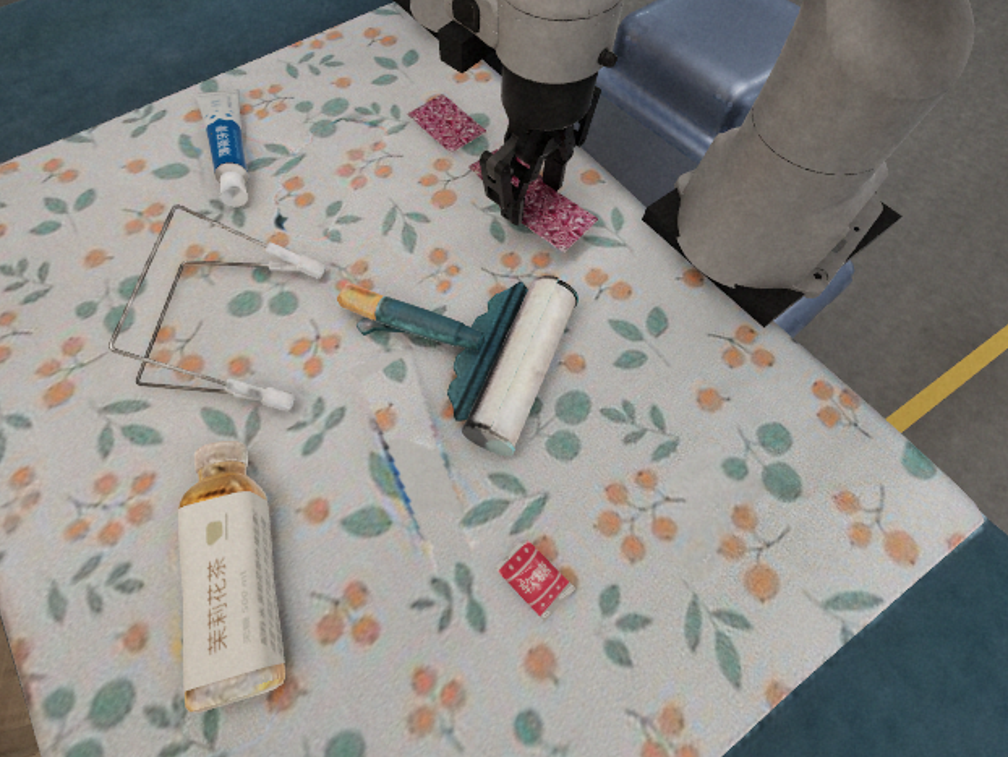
Comparing the pink card at pixel (538, 211) and the amber drink bottle at pixel (229, 611), the smaller distance from the camera belongs to the amber drink bottle.
The depth of the bent metal wires is 53.2 cm.
In this photo, of the small red candy packet and the pink patterned playing card at pixel (462, 127), the more distant one is the pink patterned playing card.
